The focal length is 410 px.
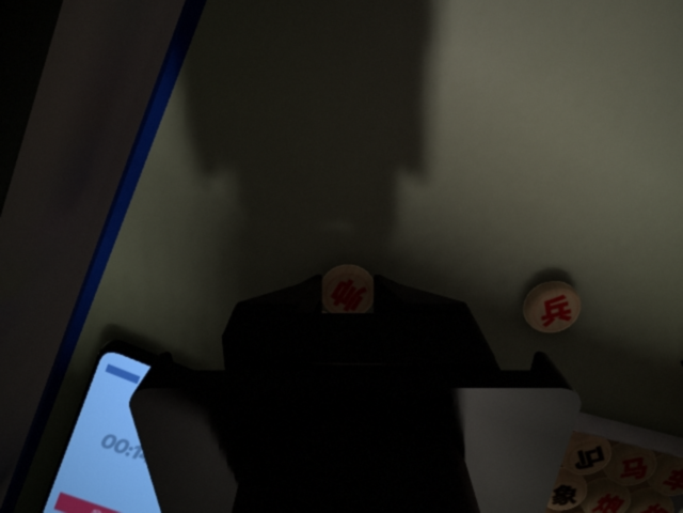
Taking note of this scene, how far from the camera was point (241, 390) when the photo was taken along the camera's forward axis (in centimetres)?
9.0

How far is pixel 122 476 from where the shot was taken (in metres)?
0.228

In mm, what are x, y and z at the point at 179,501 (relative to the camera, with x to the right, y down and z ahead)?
(-42, 64, 106)

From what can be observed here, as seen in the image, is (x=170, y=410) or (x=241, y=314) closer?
(x=170, y=410)

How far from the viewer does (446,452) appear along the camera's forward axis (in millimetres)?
89

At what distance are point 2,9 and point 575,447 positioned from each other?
28.6 cm

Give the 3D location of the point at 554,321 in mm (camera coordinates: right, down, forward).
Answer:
(103, 31, 198)

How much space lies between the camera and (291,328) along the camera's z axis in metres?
0.110

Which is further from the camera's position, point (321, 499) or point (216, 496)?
point (216, 496)

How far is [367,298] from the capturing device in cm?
19.3

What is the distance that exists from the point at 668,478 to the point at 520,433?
199 millimetres

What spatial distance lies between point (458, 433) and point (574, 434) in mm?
162

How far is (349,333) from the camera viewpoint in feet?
0.357

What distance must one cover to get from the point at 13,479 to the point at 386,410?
0.274 meters

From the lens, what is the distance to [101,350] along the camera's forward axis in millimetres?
201

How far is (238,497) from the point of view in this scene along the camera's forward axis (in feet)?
0.286
